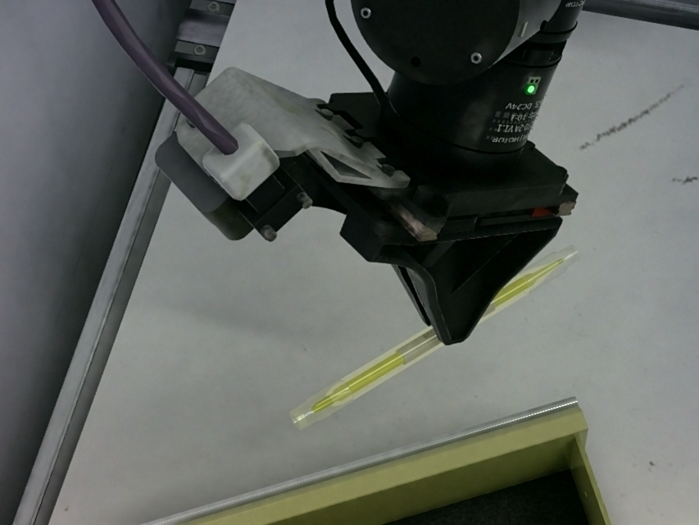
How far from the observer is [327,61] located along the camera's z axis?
2.824 ft

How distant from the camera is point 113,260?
0.838 meters

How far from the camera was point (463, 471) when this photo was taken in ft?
2.256

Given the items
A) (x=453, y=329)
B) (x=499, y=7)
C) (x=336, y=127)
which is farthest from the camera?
(x=453, y=329)

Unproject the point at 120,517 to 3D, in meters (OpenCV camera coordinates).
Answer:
(-0.115, 0.128, 0.768)

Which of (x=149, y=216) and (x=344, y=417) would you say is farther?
(x=149, y=216)

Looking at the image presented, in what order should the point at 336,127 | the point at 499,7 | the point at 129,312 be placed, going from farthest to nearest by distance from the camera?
the point at 129,312, the point at 336,127, the point at 499,7

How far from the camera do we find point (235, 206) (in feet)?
1.766

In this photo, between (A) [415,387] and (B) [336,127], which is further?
(A) [415,387]

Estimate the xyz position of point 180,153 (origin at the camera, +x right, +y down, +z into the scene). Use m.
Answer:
(-0.061, -0.039, 0.552)

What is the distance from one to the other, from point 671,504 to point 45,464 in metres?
0.320

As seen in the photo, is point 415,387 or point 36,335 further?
point 36,335

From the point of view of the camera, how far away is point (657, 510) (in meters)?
0.744

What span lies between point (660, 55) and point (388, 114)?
0.329m

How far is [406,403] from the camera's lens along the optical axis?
0.778m

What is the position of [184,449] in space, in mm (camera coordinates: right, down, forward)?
(-84, 96, 779)

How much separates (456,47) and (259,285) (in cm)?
34.9

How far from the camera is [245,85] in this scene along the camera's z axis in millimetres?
548

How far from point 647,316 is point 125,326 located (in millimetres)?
273

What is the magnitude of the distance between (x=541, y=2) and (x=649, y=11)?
39.1 cm

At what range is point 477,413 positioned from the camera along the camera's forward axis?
77.2 centimetres

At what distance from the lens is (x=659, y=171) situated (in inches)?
32.09
